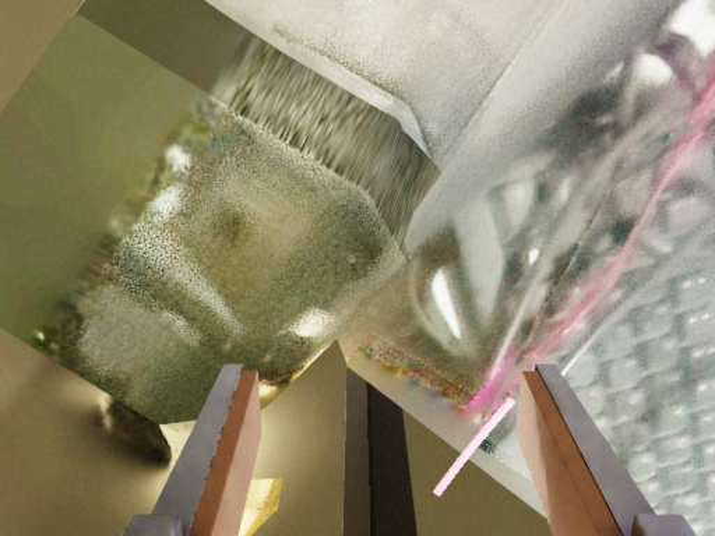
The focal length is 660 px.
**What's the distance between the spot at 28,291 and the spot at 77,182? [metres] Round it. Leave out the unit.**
0.06

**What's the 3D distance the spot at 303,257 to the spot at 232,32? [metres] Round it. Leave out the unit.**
0.11

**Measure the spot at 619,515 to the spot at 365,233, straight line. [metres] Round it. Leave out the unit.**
0.23

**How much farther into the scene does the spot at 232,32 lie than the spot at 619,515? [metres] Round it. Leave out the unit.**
0.22

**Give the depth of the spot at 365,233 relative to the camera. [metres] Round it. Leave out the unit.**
0.31

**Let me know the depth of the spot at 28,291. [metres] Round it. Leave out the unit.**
0.32

